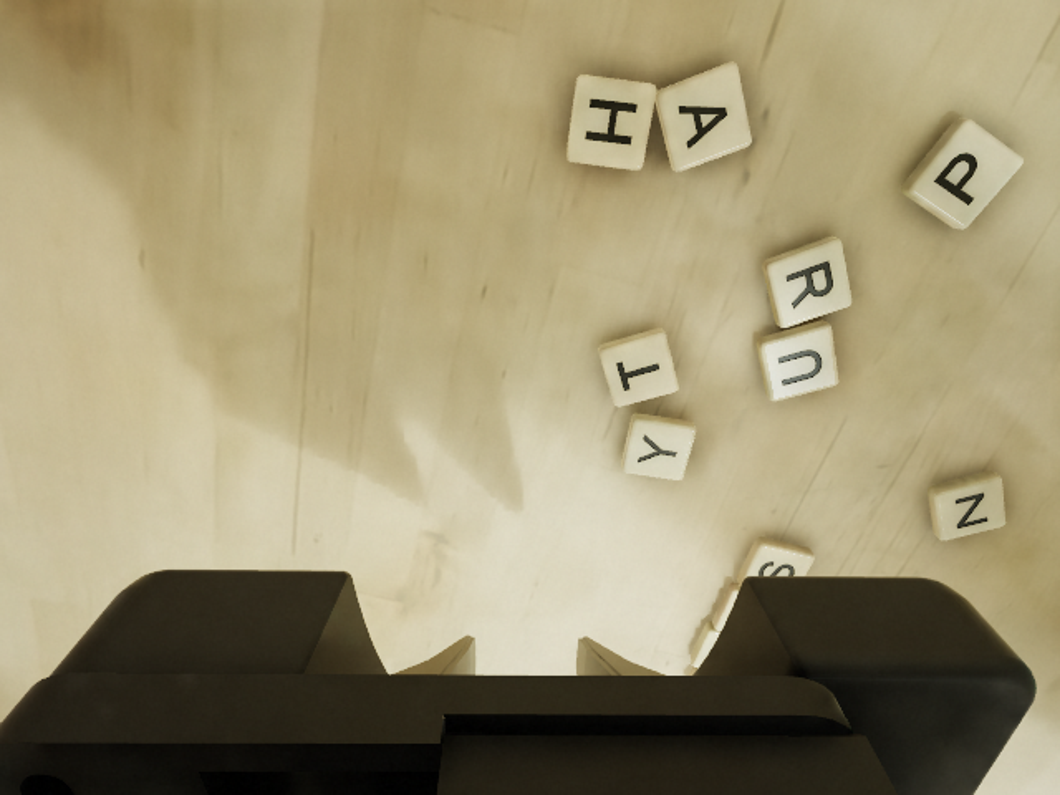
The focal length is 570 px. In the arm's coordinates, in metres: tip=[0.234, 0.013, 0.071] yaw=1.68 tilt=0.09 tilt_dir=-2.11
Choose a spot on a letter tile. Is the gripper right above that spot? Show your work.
Letter tile: pixel (706, 101)
Spot straight below the gripper: (534, 546)
Gap right in the picture ≈ 0.036 m
Gap up in the picture ≈ 0.136 m
Picture right, in the arm's axes = (cos(yaw), sin(yaw)) = (cos(1.68), sin(1.68)) = (-0.109, 0.994)
Picture up, in the arm's axes = (-sin(yaw), cos(yaw)) = (-0.994, -0.109)
Move = gap right × picture right + gap up × picture up = 0.036 × (-0.109, 0.994) + 0.136 × (-0.994, -0.109) = (-0.139, 0.021) m
New position = tip + move = (0.234, 0.013) + (-0.139, 0.021) = (0.095, 0.034) m
Distance to move = √((-0.139)² + 0.021²) = 0.141 m
Lined up (within 0.02 m)? 0.141 ≥ 0.02, so no
